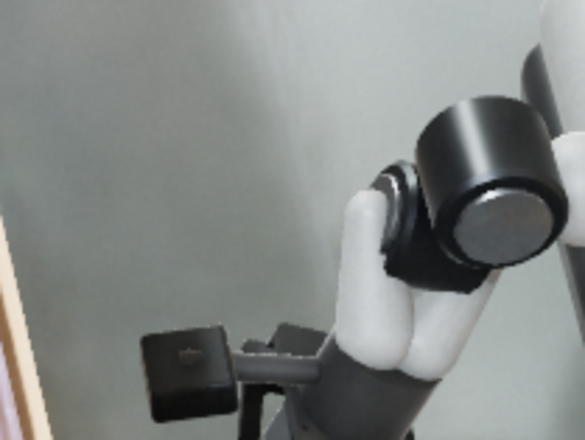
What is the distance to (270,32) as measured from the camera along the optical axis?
3531mm

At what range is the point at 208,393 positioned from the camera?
273.0 centimetres

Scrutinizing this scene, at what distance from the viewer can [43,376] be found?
11.062 feet

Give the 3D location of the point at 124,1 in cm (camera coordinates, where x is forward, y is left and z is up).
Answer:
(355.0, 10.3, 13.4)

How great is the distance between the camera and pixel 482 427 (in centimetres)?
333.9

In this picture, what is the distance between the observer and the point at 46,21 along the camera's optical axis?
3.542 m

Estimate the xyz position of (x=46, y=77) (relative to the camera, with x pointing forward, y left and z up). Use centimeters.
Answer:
(351.4, 15.0, 8.7)

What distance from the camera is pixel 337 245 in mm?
3426

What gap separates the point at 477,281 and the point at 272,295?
67.6 centimetres

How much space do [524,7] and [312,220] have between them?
0.686 ft

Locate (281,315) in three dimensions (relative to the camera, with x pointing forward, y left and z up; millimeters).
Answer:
(3395, 7, -56)

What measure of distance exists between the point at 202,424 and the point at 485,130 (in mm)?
703

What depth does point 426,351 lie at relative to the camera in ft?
8.986

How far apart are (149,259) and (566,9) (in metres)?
0.309

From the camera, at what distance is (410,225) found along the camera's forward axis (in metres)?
2.712

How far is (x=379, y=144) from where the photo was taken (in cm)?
347.3
